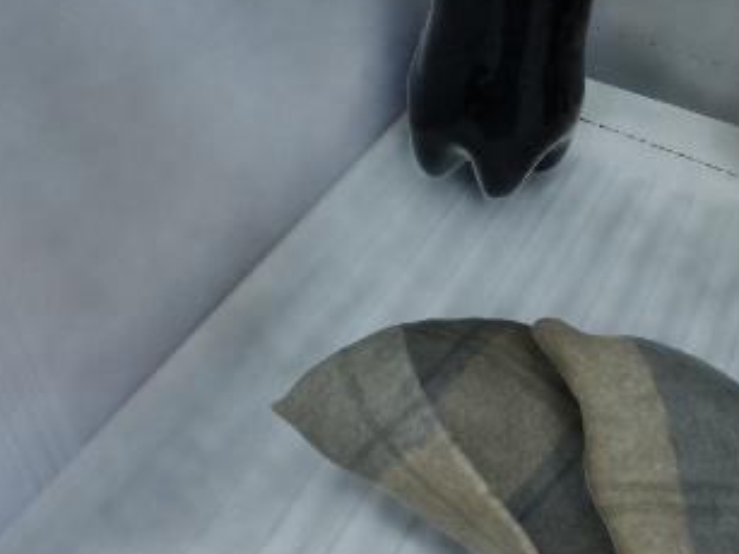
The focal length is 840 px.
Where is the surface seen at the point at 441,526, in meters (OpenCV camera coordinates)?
(0.022, 0.075, 0.243)

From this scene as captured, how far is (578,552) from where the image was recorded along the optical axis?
0.276 m

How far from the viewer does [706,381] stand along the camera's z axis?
25.4 cm

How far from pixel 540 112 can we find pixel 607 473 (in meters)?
0.197

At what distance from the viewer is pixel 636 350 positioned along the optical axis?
0.821ft

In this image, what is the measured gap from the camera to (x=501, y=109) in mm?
379

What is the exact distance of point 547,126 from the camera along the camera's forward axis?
387 mm

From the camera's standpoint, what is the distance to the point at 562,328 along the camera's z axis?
255 millimetres

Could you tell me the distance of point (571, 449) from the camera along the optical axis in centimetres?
28.5

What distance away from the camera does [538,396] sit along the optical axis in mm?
289

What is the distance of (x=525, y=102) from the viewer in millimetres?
377

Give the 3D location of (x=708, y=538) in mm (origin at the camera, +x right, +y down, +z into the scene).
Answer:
(95, 73, 221)

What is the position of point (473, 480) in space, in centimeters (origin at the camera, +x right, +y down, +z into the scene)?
(2.7, 5.2, 20.8)
